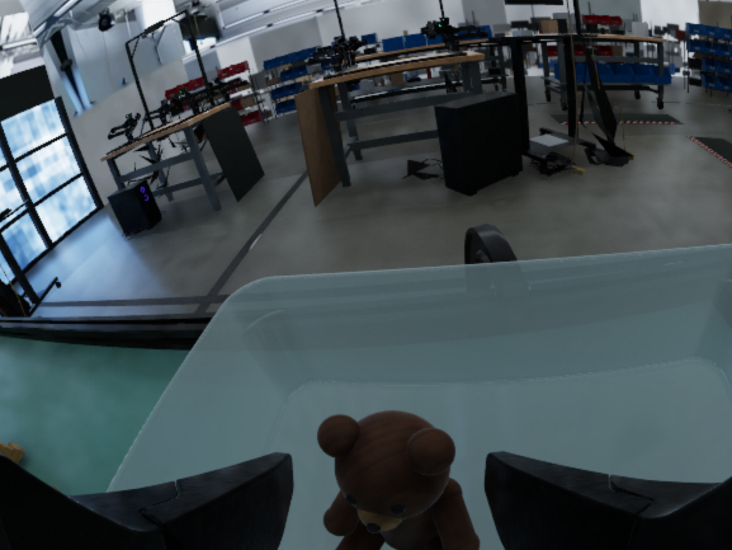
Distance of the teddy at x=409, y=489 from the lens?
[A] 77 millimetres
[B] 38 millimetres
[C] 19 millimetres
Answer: [A] 77 millimetres
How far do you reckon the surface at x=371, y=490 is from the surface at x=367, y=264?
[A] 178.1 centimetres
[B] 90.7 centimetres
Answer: [A] 178.1 centimetres
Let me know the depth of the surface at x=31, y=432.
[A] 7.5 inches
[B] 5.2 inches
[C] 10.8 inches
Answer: [A] 7.5 inches
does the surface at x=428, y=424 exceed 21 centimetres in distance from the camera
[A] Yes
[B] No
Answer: [B] No
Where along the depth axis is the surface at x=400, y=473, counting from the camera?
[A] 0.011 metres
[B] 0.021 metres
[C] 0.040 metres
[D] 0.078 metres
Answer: [D] 0.078 metres
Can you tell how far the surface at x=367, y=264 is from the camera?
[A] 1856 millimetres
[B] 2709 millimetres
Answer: [A] 1856 millimetres
